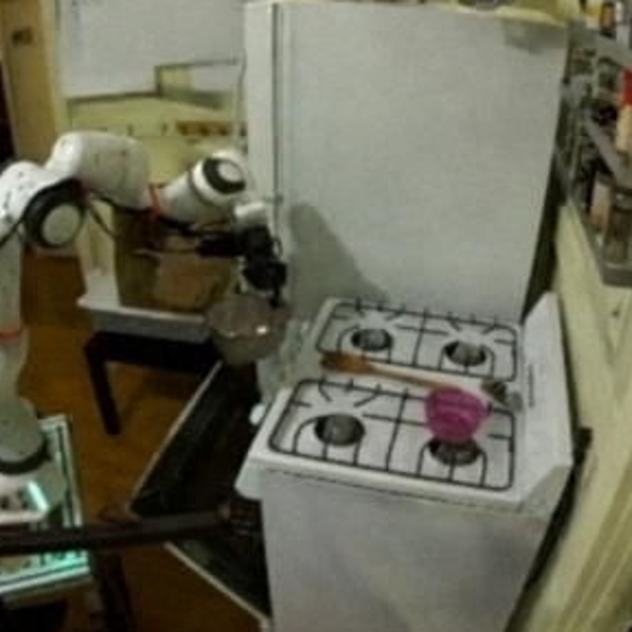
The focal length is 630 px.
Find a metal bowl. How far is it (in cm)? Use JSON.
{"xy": [249, 321], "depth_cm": 132.6}
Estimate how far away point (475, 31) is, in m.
1.24
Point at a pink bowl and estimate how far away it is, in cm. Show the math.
Position in the image: (442, 418)
Opposite edges: (426, 415), (484, 415)
Size in pixels = 484 − 426 = 58 px
Real size ≈ 11.2 cm
Distance from the camera = focal length × real size ÷ size in pixels = 630 × 11.2 ÷ 58 = 121.7 cm
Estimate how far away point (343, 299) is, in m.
1.68
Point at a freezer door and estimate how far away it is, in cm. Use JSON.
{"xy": [266, 73], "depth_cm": 138.7}
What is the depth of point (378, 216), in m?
1.53
